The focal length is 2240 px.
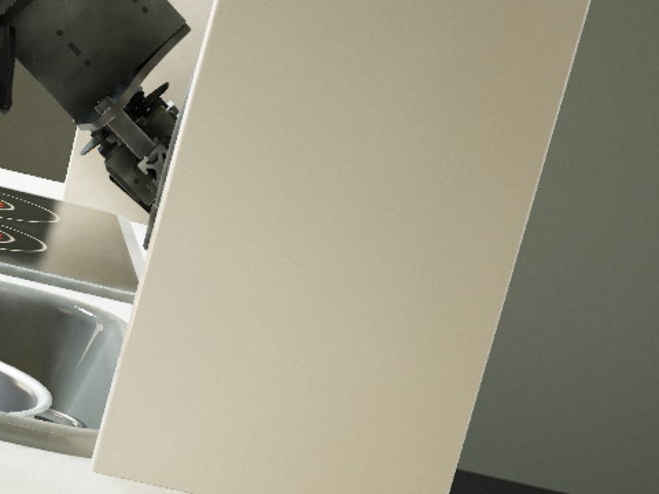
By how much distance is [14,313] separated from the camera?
845mm

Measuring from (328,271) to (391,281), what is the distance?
18mm

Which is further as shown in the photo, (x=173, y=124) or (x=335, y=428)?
(x=173, y=124)

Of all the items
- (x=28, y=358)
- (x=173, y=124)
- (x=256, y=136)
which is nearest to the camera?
(x=256, y=136)

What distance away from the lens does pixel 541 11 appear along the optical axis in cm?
60.5

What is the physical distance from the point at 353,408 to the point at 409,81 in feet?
0.299

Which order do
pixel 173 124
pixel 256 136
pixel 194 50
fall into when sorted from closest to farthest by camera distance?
pixel 256 136 → pixel 173 124 → pixel 194 50

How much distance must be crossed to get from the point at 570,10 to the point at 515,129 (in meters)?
0.036

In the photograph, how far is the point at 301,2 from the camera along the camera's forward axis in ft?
1.955

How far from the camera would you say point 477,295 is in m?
0.615

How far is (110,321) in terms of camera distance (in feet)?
2.712

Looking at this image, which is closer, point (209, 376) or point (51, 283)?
point (209, 376)

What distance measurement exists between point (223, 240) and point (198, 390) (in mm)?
42

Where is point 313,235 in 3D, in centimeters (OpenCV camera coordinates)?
(-0.4, -0.3, 60.6)

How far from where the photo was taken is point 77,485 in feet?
1.937

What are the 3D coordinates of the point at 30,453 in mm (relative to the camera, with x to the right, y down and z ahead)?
(-82, 57, 612)

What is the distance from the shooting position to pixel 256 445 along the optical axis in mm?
614

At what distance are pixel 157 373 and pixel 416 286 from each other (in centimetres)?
7.5

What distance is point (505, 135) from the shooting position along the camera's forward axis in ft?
1.998

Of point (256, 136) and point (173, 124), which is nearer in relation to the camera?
point (256, 136)

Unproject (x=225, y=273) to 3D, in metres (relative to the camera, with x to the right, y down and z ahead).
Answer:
(-0.028, 0.007, 0.605)

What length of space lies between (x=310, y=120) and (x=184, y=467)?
0.101 meters

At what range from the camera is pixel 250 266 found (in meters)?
0.605
